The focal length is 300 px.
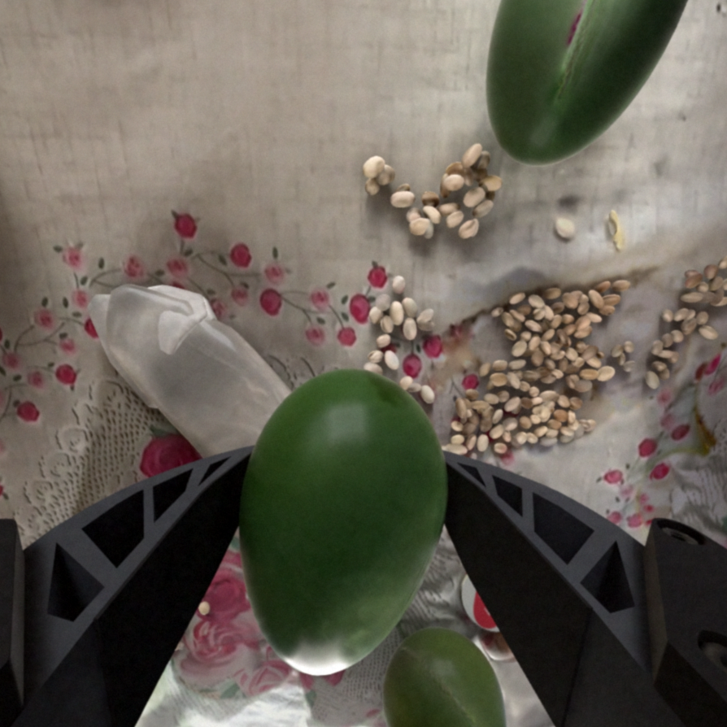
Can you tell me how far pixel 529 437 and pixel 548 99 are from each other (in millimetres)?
156

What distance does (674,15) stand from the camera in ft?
0.323

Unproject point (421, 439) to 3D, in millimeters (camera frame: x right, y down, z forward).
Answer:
(15, 21, 81)

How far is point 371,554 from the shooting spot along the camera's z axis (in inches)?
2.69

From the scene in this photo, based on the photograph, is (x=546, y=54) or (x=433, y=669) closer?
(x=546, y=54)

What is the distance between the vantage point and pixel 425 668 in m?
0.174

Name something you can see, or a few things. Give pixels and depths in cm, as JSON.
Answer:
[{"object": "white wrapped packet", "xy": [242, 393], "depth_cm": 13.6}]

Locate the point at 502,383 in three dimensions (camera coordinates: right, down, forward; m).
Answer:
(0.074, 0.012, 0.166)

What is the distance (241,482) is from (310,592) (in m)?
0.036

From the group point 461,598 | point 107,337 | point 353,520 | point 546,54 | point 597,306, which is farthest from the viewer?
point 461,598

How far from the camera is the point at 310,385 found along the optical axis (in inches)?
3.49

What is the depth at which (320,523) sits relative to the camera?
0.223 feet

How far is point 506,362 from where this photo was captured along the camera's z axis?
166 millimetres

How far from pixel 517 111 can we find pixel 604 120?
0.102 ft

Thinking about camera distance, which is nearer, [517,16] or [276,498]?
[276,498]

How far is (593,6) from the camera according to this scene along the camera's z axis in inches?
3.61

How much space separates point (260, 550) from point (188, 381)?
8.9cm

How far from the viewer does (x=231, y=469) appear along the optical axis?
81 mm
